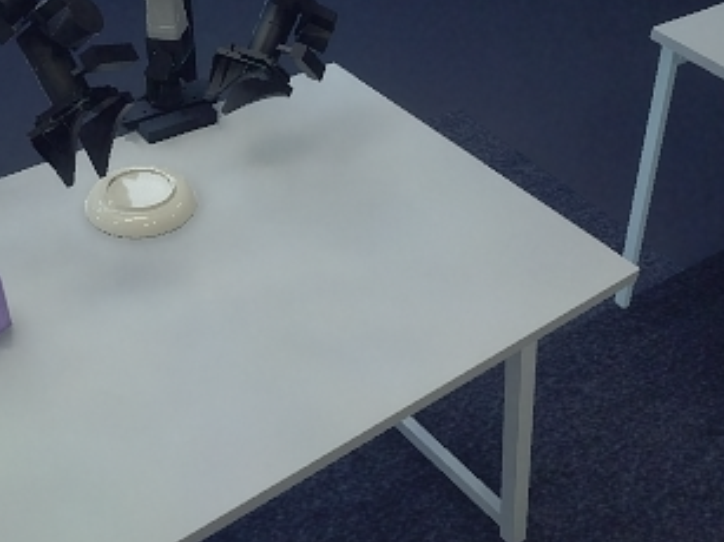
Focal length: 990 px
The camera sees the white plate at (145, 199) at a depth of 1.60 metres.
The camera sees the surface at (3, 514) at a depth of 1.16 metres.
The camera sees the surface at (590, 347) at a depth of 2.50 metres.
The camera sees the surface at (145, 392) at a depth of 1.32 metres.
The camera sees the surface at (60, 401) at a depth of 1.30 metres.
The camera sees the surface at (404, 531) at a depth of 2.05 metres.
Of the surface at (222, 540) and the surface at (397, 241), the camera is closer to the surface at (397, 241).
